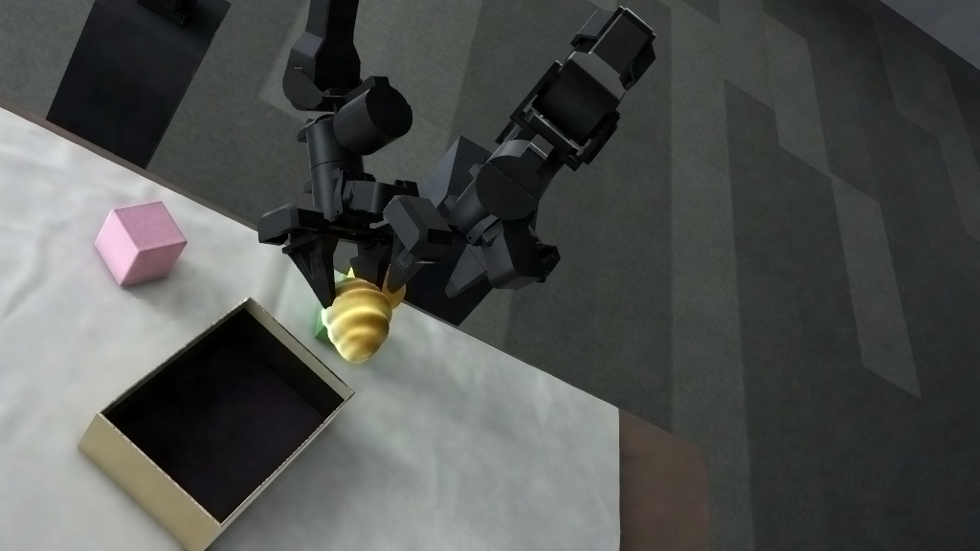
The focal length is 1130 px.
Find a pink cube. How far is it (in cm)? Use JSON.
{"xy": [133, 258], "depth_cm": 120.1}
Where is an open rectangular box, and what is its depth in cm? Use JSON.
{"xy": [184, 458], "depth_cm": 114.2}
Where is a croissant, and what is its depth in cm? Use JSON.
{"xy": [349, 310], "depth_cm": 113.3}
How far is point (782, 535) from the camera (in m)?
2.807
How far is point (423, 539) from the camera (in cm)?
124.5
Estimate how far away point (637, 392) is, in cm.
284.1
